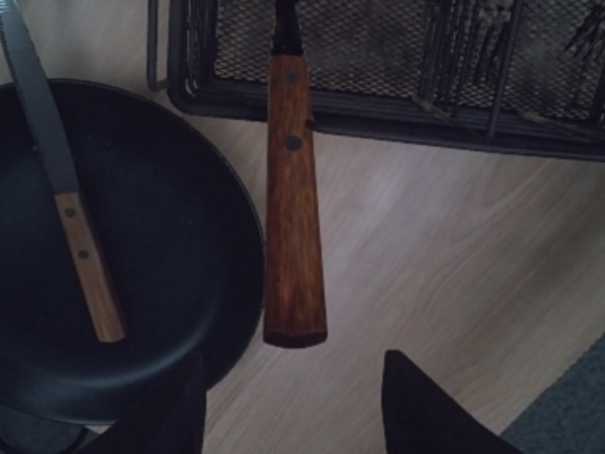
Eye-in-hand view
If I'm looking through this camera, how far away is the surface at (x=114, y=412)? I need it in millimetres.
The depth is 354 millimetres.
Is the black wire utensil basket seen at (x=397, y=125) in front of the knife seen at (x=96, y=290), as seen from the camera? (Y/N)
Y.
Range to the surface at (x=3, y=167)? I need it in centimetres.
The surface at (x=3, y=167) sits about 31.3 centimetres away.
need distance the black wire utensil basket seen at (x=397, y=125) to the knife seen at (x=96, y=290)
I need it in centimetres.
About 21.6 centimetres, straight-line.
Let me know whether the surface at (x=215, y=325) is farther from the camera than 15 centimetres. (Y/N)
Y.
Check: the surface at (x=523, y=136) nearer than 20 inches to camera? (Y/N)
Y.
